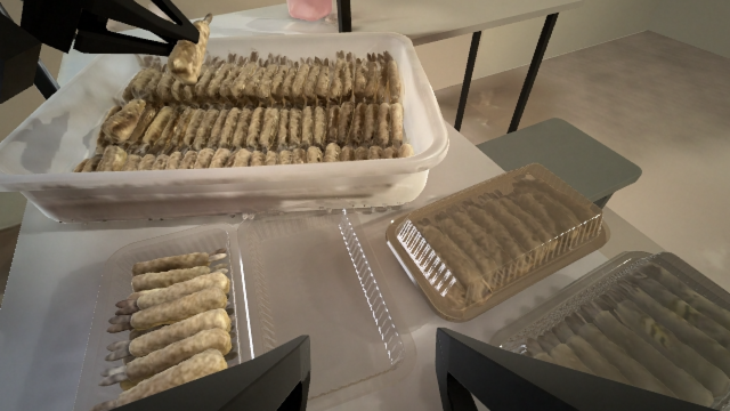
**How far is it from the fingertips to the packed clear container at [452, 264]? Reply in plain English.**
Looks like 165 mm.

**how to center the jaws on the spot at pixel [281, 194]? left or right, up or down, how much
Reply in plain English.**
88 mm left and 15 mm up, roughly.

**gripper to the spot at pixel [234, 175] move?? left right up down fwd back
Reply in plain English.**
I'd say 120 mm left, 38 mm up and 211 mm forward.

**Left or right: which way must the jaws travel to line up with the shrimp at [207, 299]? Reply in plain English.**
Left, judging by the image.

**how far is the spot at pixel [31, 15] off the gripper centerline, left or right? Reply in plain English.**
Probably 227 mm left.

**What is the forward (approach-axis) distance from the jaw tips to the spot at pixel [31, 15]? Reply in plain English.**
150 mm.

**Forward gap along the approach axis between gripper tips and the shrimp at [207, 299]? Reply in plain English.**
150 mm more.

